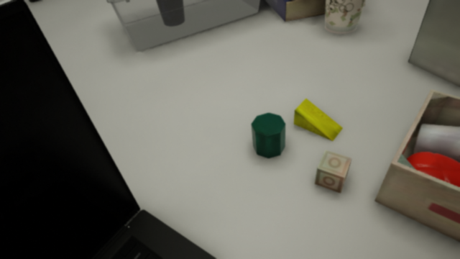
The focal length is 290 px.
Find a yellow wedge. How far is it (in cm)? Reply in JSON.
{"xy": [325, 128], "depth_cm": 37.7}
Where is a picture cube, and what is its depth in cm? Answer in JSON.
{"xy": [333, 170], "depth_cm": 30.3}
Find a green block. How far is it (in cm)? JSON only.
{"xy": [272, 147], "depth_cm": 34.8}
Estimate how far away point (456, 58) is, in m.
0.407
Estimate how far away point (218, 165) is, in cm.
36.2
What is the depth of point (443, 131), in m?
0.306
